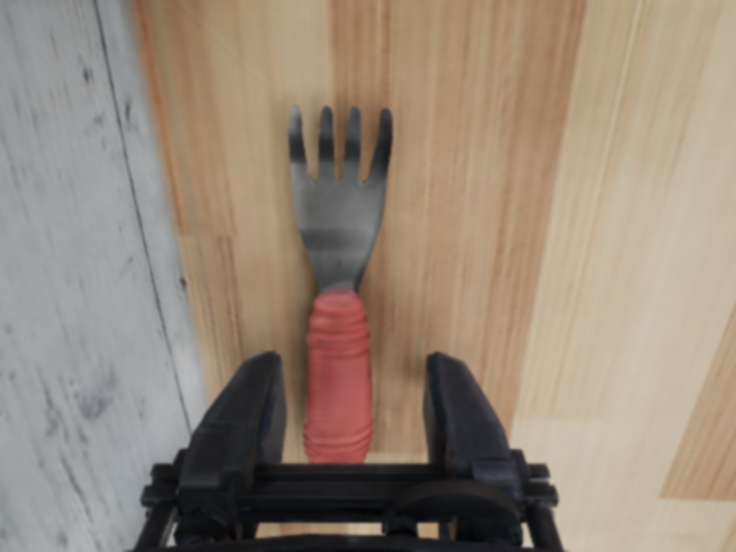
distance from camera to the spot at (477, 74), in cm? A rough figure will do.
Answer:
13 cm from the camera.
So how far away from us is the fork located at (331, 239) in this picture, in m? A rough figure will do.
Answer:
0.15 m.
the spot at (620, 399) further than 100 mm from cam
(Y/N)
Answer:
Y
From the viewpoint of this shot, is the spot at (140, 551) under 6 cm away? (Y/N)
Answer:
N
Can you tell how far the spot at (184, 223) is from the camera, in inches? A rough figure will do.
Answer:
6 in.
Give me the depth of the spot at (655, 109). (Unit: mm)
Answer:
Looks like 134 mm.
